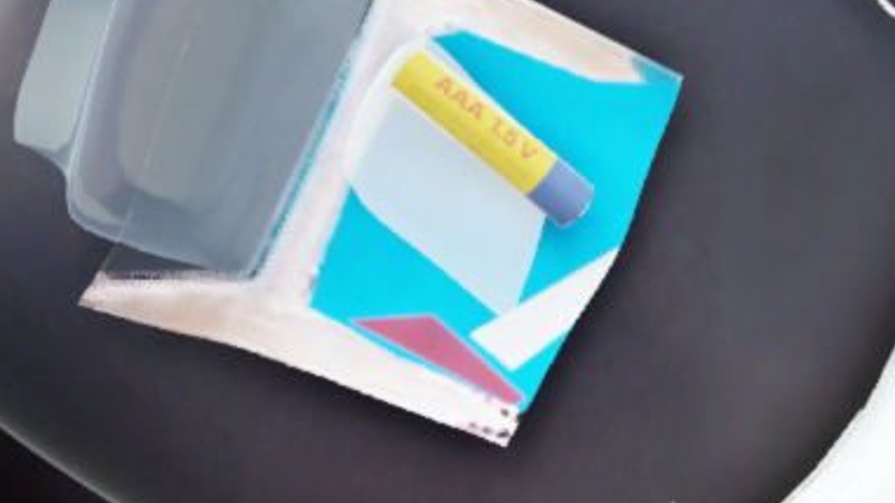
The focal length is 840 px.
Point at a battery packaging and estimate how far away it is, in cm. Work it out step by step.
Position in the image: (405, 177)
Endpoints: (364, 96), (540, 238)
Span in the image = sqrt((540 - 364)^2 + (238 - 96)^2) = 226 px
Actual span: about 4.3 cm
Distance from the camera = focal length * actual span / span in the image = 840 * 4.3 / 226 = 16.0 cm
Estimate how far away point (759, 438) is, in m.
0.176
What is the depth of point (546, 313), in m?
0.166
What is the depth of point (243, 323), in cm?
16.1
